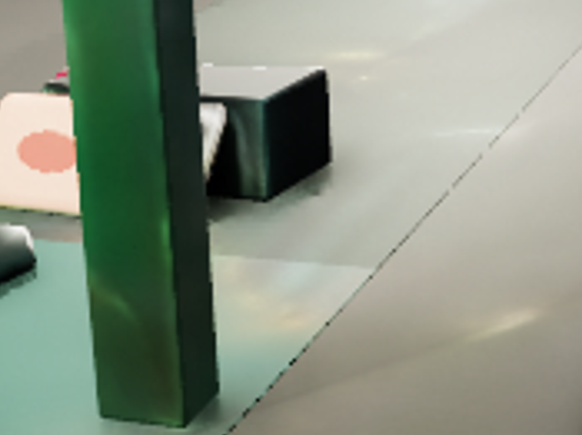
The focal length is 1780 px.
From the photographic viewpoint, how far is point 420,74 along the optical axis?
58.70 inches

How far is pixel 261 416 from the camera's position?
876mm

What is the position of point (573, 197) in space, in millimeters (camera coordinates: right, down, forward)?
(184, -13, 1169)

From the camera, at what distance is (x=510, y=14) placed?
1687 mm

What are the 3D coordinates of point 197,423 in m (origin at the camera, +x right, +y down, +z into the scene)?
(-0.045, 0.100, 0.870)

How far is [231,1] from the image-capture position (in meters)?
1.817

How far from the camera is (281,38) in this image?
164.8 cm

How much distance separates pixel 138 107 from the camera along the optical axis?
0.812 m

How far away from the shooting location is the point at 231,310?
1008 millimetres

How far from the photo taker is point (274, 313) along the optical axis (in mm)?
1000

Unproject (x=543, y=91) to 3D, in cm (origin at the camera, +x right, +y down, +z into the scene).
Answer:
(20.1, -10.1, 142.4)

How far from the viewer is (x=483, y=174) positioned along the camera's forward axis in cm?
122.6
